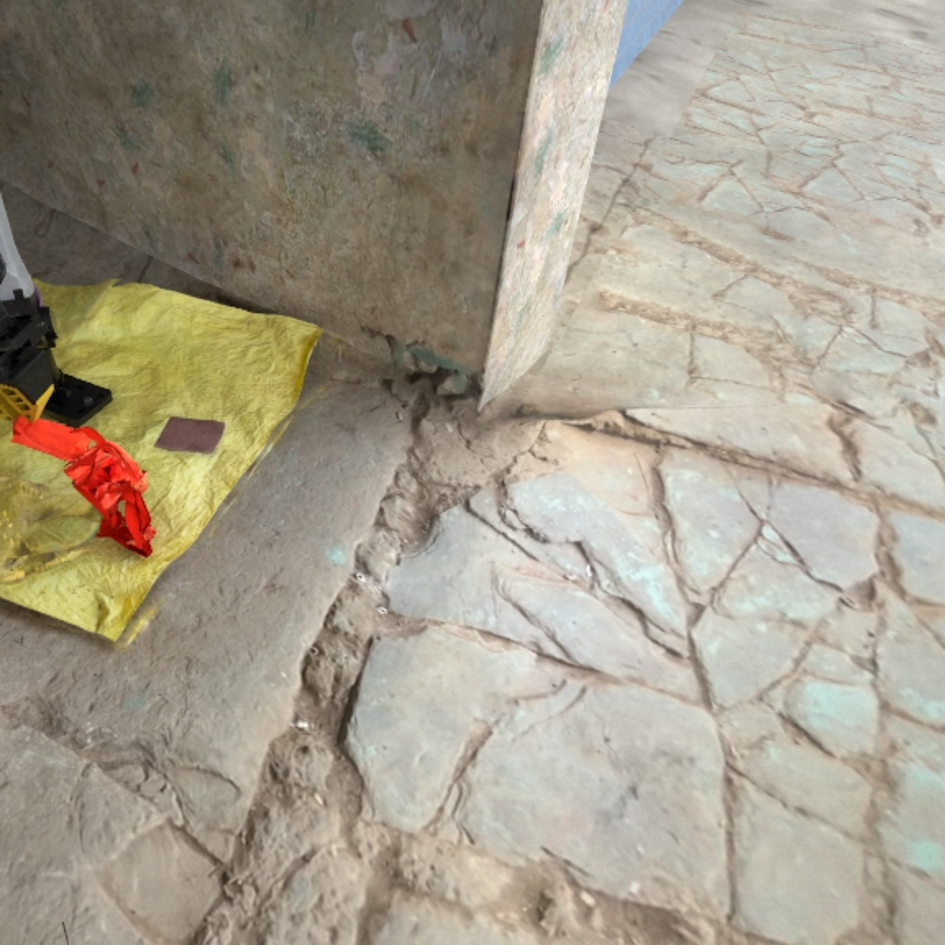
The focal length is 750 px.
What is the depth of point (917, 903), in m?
0.664
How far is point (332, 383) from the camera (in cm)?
106.2
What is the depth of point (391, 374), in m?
1.043
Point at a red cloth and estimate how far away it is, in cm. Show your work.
Position in the image: (136, 537)
Edges: (45, 420), (152, 539)
Size in pixels = sqrt((152 - 45)**2 + (539 - 420)**2) = 160 px
Physical size ~ 16.2 cm
Depth = focal length * physical size / size in pixels = 750 * 16.2 / 160 = 75.9 cm
